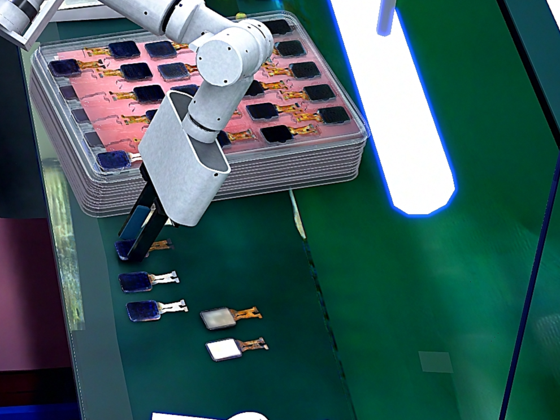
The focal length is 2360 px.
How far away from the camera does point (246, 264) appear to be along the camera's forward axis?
9.843 ft

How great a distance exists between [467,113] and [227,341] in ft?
2.006

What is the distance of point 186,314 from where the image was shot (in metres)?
2.914

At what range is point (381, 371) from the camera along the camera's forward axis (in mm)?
2871

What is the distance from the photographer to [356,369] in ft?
9.412

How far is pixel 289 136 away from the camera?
122.07 inches

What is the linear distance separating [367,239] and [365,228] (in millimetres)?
23

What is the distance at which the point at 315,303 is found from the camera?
116.34 inches

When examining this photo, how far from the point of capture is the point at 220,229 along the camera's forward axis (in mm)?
3049

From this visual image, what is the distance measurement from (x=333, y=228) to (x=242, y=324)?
0.233m

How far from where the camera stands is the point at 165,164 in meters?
2.892

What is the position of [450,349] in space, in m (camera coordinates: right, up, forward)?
(0.211, -0.172, 2.917)

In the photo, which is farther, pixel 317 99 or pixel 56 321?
pixel 56 321

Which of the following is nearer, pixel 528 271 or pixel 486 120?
pixel 528 271

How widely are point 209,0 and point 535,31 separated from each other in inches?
19.07

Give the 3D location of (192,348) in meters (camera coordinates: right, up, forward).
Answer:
(-0.106, -0.168, 2.867)

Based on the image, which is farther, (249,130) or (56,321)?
(56,321)
